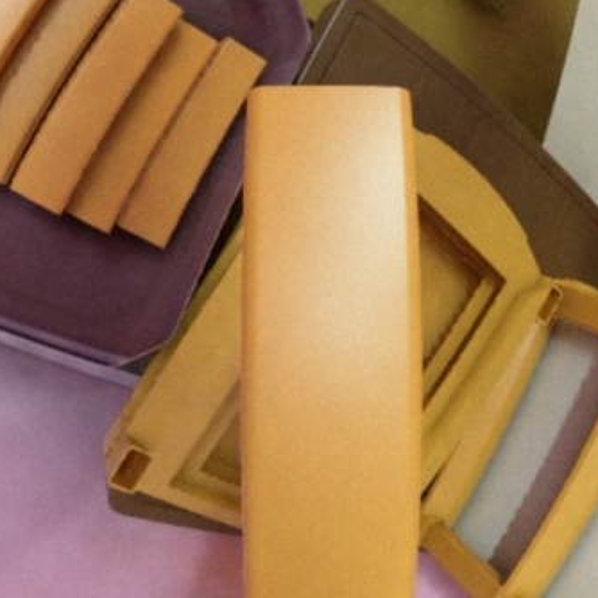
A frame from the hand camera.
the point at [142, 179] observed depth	11.6 inches.
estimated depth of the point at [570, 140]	44.0 inches.
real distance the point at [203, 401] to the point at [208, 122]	7.2 inches.
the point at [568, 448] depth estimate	17.2 inches.
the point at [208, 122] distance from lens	11.8 inches.
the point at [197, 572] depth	15.7 inches.
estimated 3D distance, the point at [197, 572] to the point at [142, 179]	13.0 inches.
